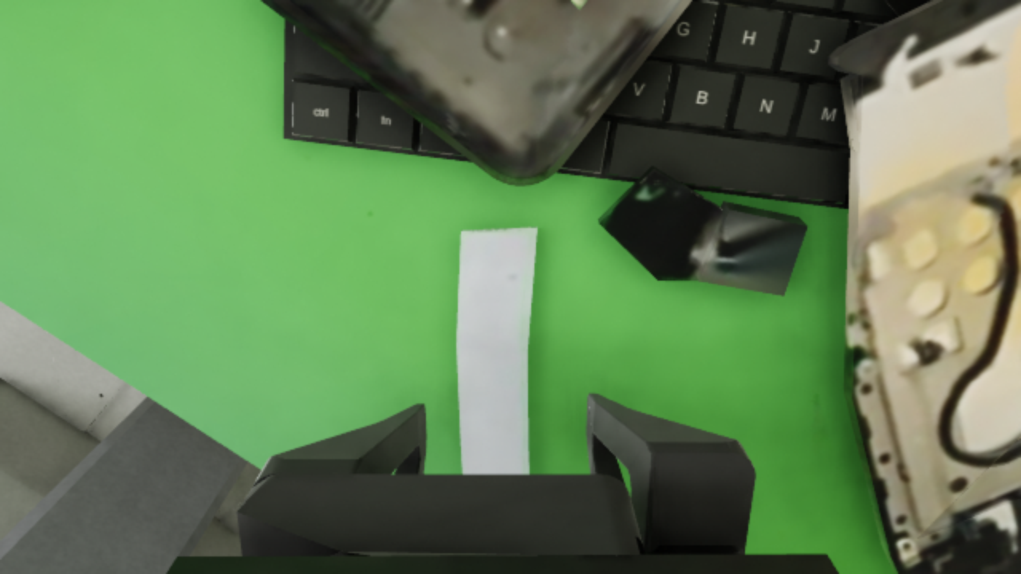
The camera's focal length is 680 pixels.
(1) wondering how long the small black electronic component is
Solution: Around 5.6cm
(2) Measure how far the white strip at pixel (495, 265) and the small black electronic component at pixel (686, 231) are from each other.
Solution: Around 5.6cm
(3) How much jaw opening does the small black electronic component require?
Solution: Around 2.5cm
